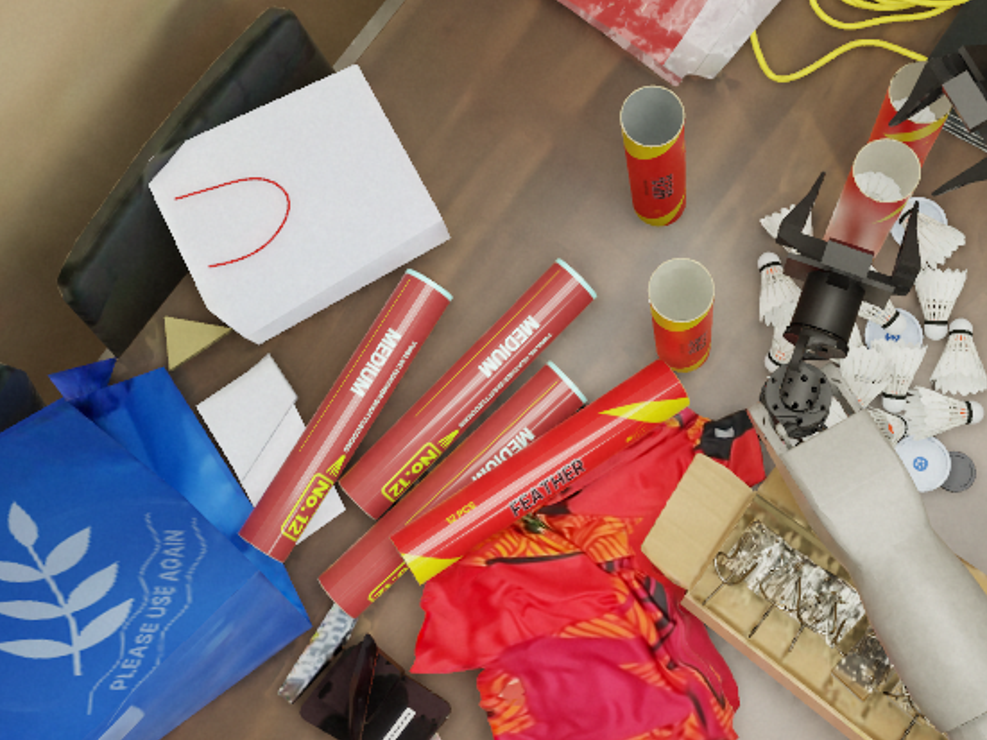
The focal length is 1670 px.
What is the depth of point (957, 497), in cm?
174.0
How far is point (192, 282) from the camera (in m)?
1.915
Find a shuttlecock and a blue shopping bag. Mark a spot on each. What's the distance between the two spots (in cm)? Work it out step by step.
Shuttlecock: at (937, 283), depth ≈ 174.5 cm
Blue shopping bag: at (117, 567), depth ≈ 164.4 cm
Offset in the image plane ≈ 88.0 cm
Depth offset = 174.5 − 164.4 = 10.1 cm
Distance = √(offset in the image plane² + depth offset²) = √(88.0² + 10.1²) = 88.6 cm
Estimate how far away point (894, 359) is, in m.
1.733
